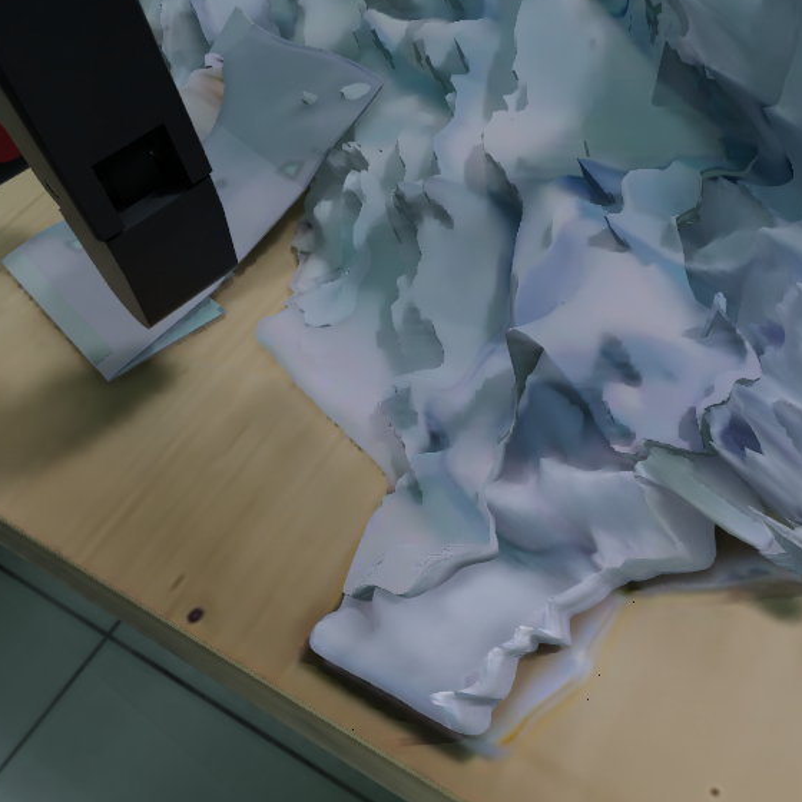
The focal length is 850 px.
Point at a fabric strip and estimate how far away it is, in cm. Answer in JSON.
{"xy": [271, 131], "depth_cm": 37.9}
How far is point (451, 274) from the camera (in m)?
0.310
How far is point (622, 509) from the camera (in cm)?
26.0
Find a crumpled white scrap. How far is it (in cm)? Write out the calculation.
Pixel: (590, 542)
Opposite edges: (432, 719), (658, 447)
Apparent span = √((658 - 432)² + (719 - 447)²) = 354 px
True span ≈ 10.5 cm
Distance = focal length × true span / apparent span = 850 × 10.5 / 354 = 25.2 cm
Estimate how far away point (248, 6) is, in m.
0.410
